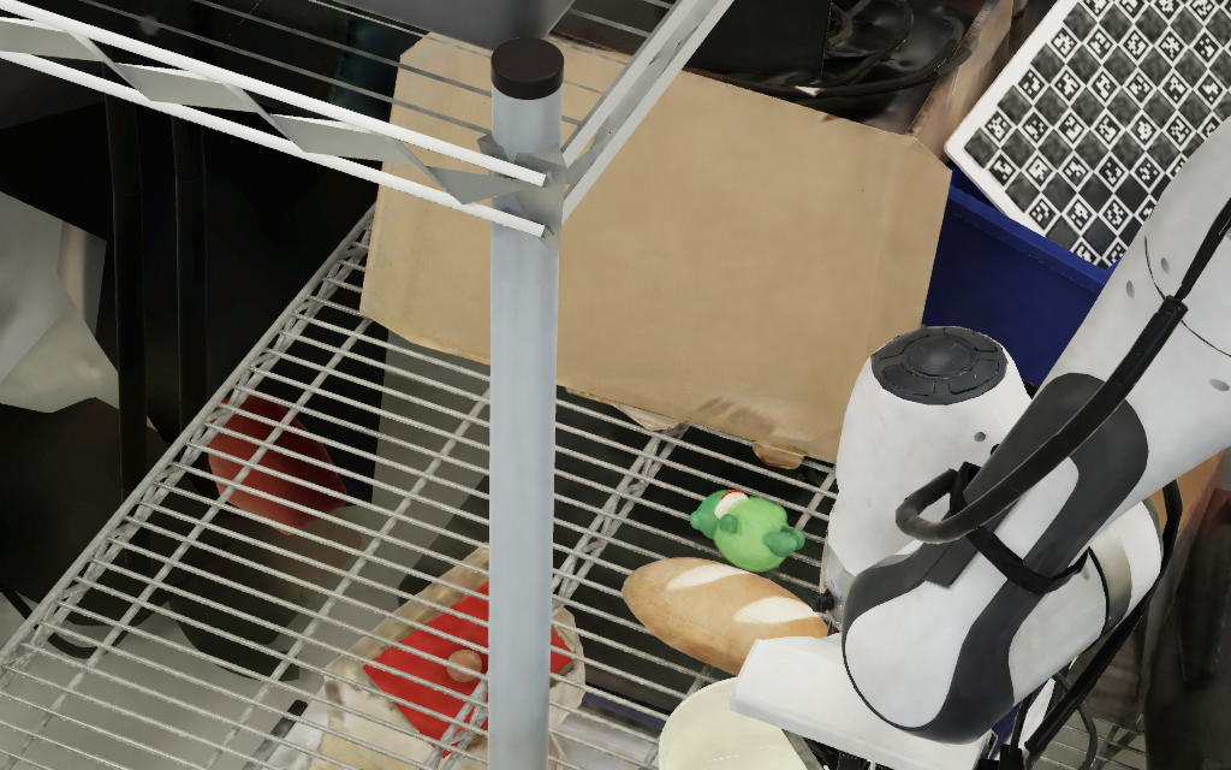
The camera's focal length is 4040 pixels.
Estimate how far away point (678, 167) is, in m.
2.543
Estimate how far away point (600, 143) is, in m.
1.493
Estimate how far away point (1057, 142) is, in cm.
260.8
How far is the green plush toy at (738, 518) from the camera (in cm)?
260.9
